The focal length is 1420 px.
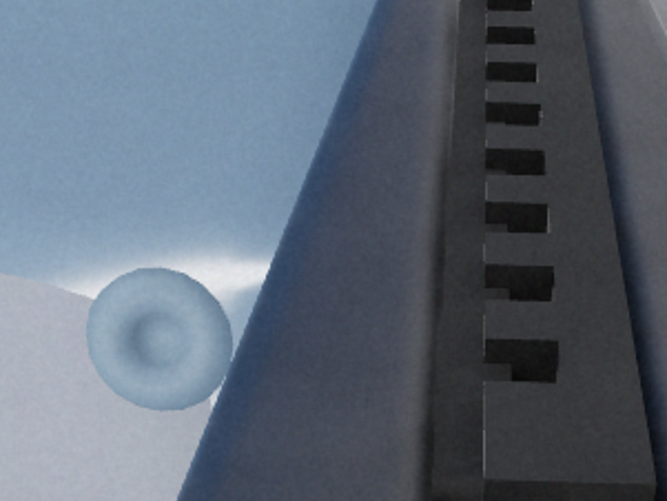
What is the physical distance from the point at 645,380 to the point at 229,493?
1.1 centimetres

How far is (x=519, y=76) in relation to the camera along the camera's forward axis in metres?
0.06

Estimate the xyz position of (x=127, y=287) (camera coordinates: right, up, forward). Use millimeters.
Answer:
(-15, -3, 104)

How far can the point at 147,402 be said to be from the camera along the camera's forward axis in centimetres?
10.6

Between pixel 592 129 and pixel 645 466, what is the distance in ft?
0.06

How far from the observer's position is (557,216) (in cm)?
4.4

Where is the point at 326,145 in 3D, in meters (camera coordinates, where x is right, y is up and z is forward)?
(0.000, 0.004, 0.049)

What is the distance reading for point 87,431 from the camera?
4.24 inches

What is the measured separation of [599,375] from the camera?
0.04m

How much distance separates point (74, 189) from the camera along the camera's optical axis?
4.08 inches

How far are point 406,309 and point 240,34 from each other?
0.06m

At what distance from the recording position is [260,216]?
101 mm

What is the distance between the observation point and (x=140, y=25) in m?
0.10

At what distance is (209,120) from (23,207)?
0.01m

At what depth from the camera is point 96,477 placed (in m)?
0.11

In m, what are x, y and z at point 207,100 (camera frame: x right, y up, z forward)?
(-0.009, 0.010, 0.100)
